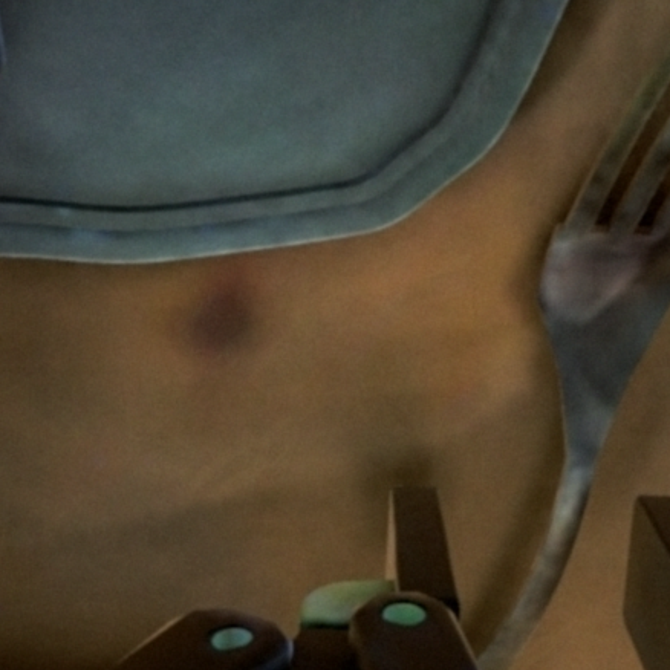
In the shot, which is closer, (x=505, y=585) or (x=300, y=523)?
(x=300, y=523)

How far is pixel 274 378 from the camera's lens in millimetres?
150

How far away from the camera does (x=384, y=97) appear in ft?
0.374

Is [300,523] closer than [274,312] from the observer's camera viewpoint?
No

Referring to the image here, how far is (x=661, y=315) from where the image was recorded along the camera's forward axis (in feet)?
0.502

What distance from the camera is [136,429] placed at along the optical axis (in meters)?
0.152

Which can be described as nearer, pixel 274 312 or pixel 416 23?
pixel 416 23

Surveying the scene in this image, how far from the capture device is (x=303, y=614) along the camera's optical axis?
0.131 meters

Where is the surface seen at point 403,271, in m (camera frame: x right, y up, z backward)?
(0.009, 0.008, -0.143)

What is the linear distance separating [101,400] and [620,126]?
0.074m

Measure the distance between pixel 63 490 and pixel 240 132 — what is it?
0.066 m

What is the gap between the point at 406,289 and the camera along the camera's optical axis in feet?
0.475

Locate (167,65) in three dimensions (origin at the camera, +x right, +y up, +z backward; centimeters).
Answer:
(-1.6, 2.6, -10.7)

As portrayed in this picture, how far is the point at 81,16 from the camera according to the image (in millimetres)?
102

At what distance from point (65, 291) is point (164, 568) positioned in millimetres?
56

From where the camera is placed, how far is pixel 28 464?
152mm

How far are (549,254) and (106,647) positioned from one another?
0.098 metres
